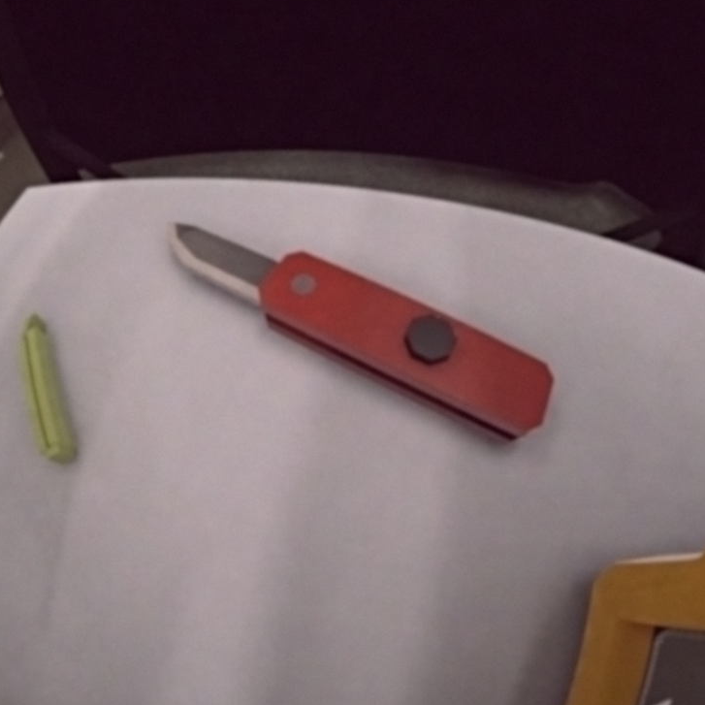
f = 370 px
The light green block at pixel <61, 452> or pixel <199, 265>: which one is farther away from the camera?
pixel <199, 265>
The knife at pixel <436, 369> — depth?
101 millimetres
Pixel <74, 447> is how far from the camera?
98 millimetres
So how far away from us is pixel <73, 455> in this picture?
97 millimetres
distance camera pixel <338, 276>
114 millimetres
